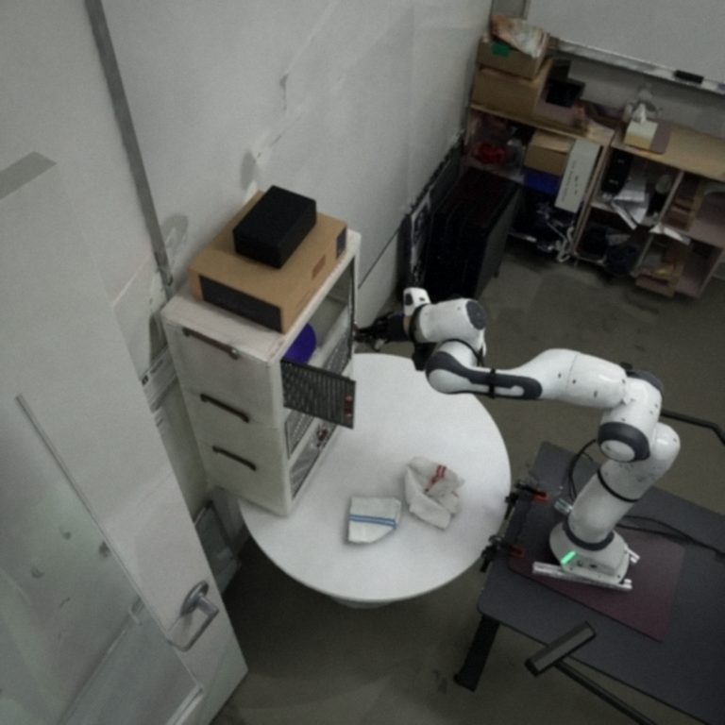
Operator: Ranking the white towel near [437, 496] and the cabinet tier near [227, 426] by distance from the camera, which comes out farther?
Robot: the white towel
Operator: Ranking the cardboard box near [272, 299] and the point at [379, 196] by distance from the camera, which comes out farther?
Robot: the point at [379, 196]
Operator: Ranking the point at [133, 49] and the black case near [278, 212] by distance from the camera, which comes out farther?
Robot: the black case near [278, 212]
Operator: Ranking the point at [284, 211] and the point at [663, 665] by distance from the camera, which comes out farther?
Robot: the point at [663, 665]
